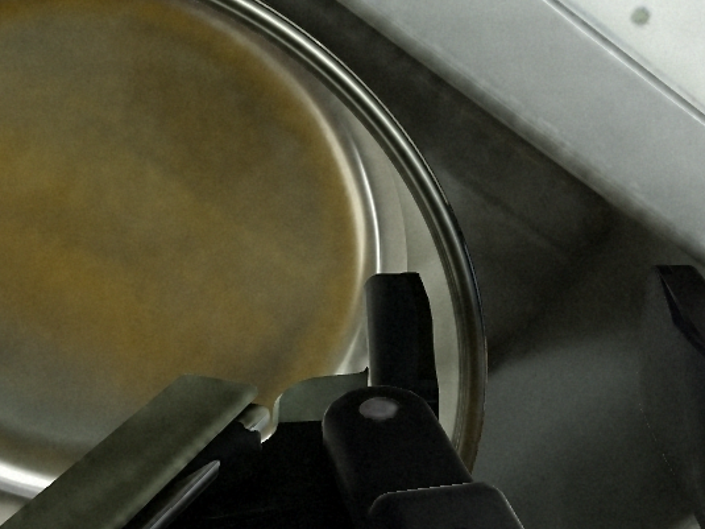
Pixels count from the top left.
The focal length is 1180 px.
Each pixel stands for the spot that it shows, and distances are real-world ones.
### What distance separates point 608,165 from point 693,252?
0.7 inches

### Of the two, point 99,281 and point 693,252, which is closest to the camera?
point 693,252

### Determine whether point 651,260 is positioned at a distance of less than 20 inches from the camera.
yes

### How much distance separates the camera from point 11,484?
9.4 inches

